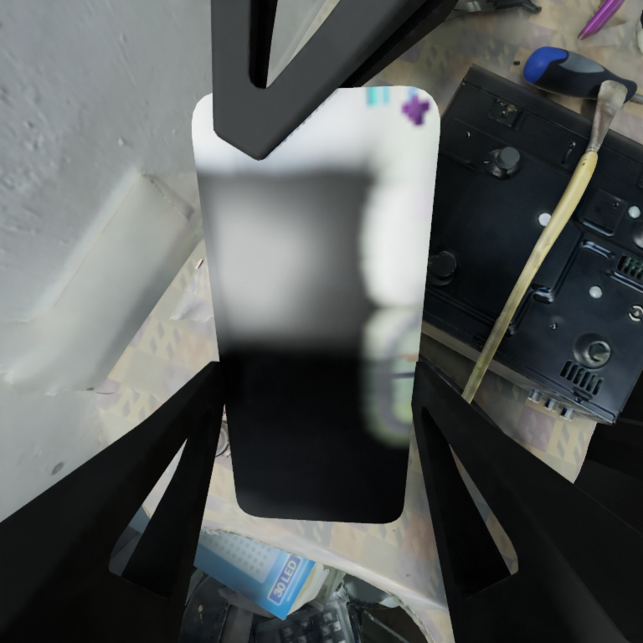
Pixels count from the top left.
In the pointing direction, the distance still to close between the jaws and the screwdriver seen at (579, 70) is 25.3 cm.
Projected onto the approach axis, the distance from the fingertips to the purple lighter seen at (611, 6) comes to 29.3 cm.
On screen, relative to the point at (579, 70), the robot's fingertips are lower.
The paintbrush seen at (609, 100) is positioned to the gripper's right.
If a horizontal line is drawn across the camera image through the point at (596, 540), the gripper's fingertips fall above it.
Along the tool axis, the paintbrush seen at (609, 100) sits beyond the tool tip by 21.4 cm.
